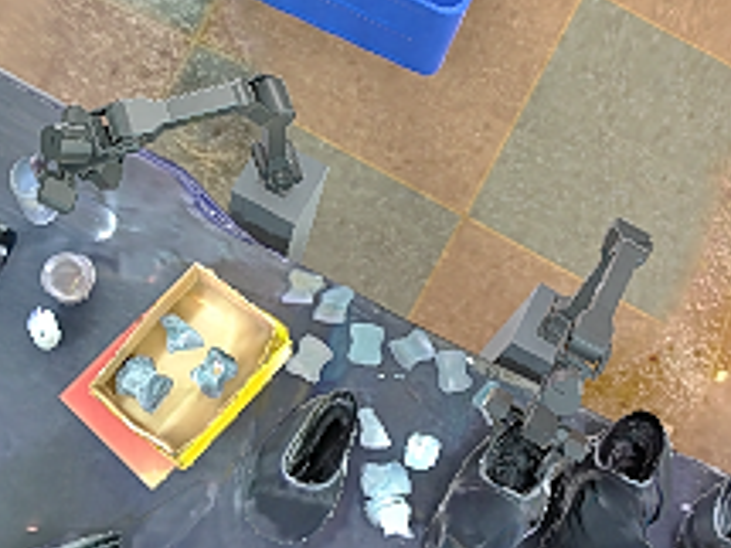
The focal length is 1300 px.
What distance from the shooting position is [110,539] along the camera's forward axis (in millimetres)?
2284

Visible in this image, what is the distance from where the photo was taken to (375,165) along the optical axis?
134.57 inches

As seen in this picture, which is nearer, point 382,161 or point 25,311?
point 25,311

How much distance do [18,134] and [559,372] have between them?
1.145m

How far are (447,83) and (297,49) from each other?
1.336 feet

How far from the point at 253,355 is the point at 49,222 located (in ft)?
1.512

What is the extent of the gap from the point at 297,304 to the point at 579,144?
130.8cm

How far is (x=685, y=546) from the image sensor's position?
2.388m

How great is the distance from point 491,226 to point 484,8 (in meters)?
0.640

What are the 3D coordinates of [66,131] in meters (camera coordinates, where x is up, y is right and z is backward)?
(0.221, -0.460, -2.072)

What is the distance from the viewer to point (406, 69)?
351.4 centimetres

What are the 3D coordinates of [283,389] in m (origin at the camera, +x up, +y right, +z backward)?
(-0.215, -0.150, -2.446)

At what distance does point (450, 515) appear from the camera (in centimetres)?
231.8

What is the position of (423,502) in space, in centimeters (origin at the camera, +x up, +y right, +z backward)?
(-42.4, 10.8, -242.2)

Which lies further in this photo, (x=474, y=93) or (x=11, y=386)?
(x=474, y=93)

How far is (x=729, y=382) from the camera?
3363 millimetres

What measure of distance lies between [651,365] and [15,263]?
5.471ft

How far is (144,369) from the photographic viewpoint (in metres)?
2.306

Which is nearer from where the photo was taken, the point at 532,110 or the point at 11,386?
the point at 11,386

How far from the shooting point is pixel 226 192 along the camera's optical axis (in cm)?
334.0

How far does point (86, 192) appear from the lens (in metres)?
2.511
